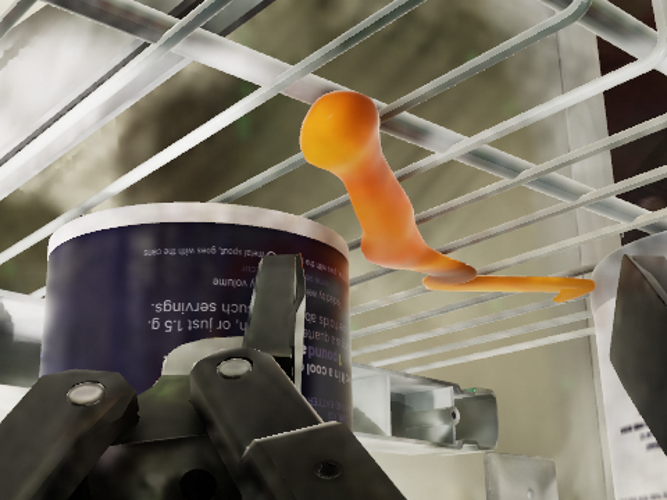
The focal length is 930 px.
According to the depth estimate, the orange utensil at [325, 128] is eighteen centimetres from the camera.
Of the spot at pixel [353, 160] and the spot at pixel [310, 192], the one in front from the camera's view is the spot at pixel [353, 160].
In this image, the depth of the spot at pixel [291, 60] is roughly fifty-eight centimetres.
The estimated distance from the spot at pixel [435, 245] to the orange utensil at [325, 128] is forty-five centimetres.
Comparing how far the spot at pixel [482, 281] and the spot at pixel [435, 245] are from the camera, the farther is the spot at pixel [435, 245].
